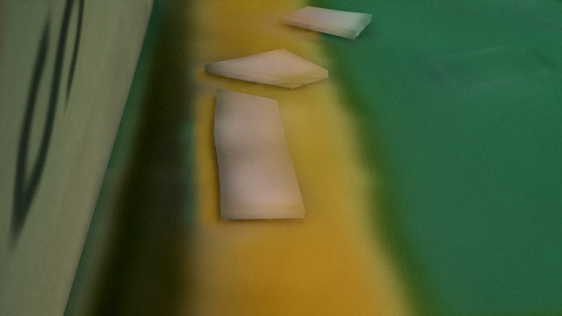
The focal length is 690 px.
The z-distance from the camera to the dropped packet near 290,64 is 25 centimeters.
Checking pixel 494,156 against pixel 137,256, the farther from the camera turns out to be pixel 494,156.
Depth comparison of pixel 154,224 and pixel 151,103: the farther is pixel 151,103.
